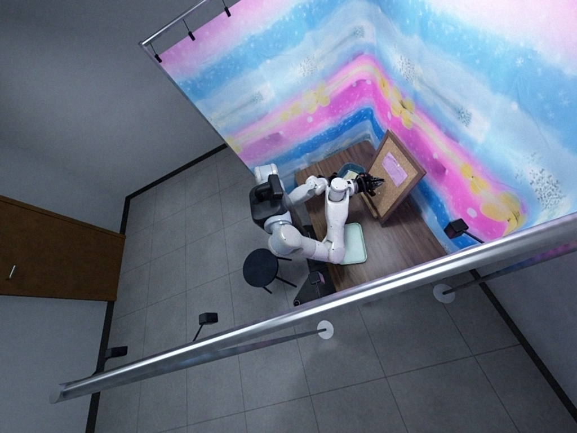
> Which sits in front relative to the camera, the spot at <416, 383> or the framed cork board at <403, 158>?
The framed cork board at <403, 158> is closest.
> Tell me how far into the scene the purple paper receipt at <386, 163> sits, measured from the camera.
Somewhere near 1.07 meters.
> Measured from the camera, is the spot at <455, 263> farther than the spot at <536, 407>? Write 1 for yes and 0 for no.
0
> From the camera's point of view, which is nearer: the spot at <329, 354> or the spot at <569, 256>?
The spot at <569, 256> is nearer the lens.
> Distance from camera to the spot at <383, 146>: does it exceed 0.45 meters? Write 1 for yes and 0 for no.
1
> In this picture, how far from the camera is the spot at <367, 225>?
Depth: 1.29 meters.
